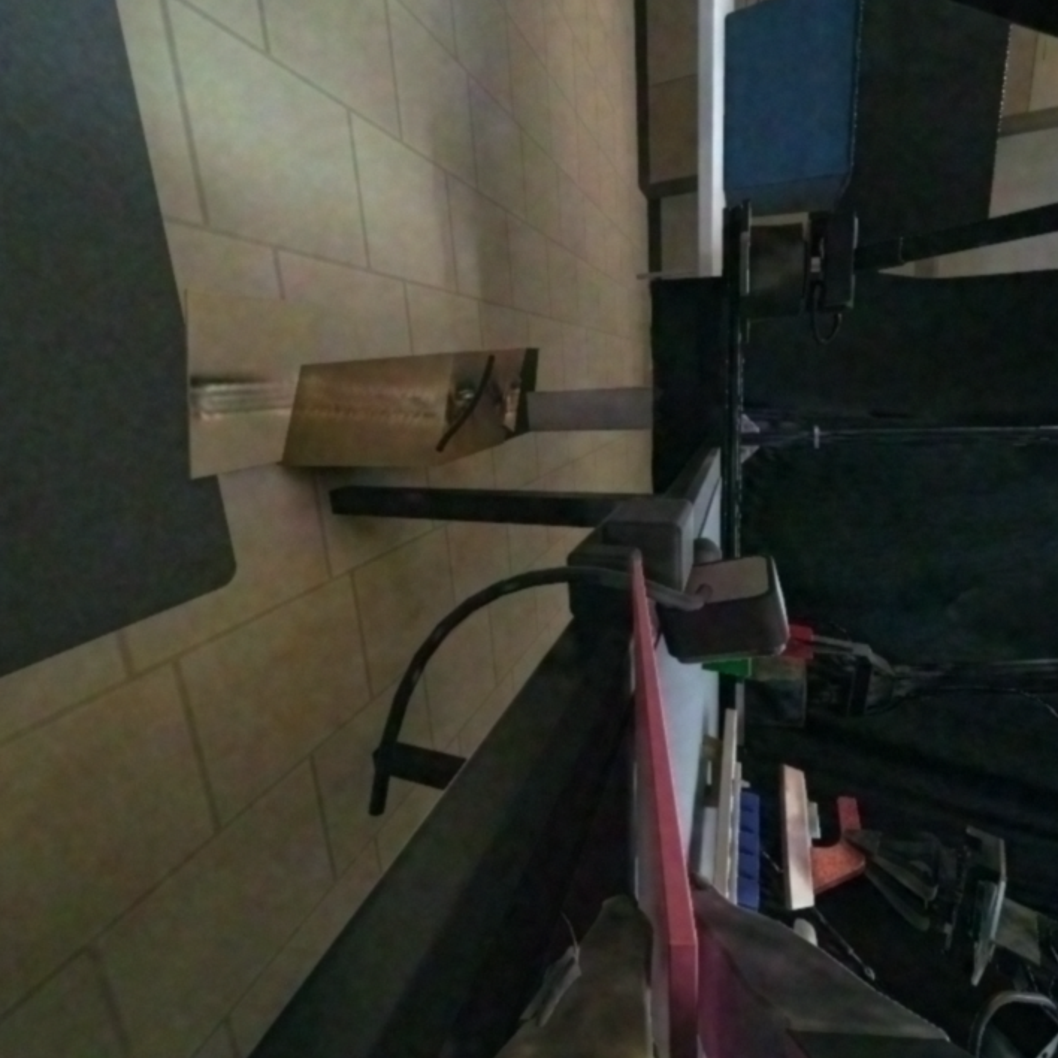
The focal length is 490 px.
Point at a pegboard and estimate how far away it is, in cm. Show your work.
Location: (746, 874)
Edges: (743, 780), (743, 903)
Span in the image = 903 - 780 = 123 px
Real span ≈ 8.7 cm
Distance = focal length · real span / span in the image = 490 · 8.7 / 123 = 34.7 cm
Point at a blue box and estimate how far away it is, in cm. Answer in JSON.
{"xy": [764, 62], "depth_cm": 95.6}
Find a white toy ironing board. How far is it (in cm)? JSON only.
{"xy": [725, 750], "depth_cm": 40.9}
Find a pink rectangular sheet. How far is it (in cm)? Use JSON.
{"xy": [667, 915], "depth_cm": 4.6}
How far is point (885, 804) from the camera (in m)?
0.809
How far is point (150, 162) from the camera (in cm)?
67.8
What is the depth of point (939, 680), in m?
0.636
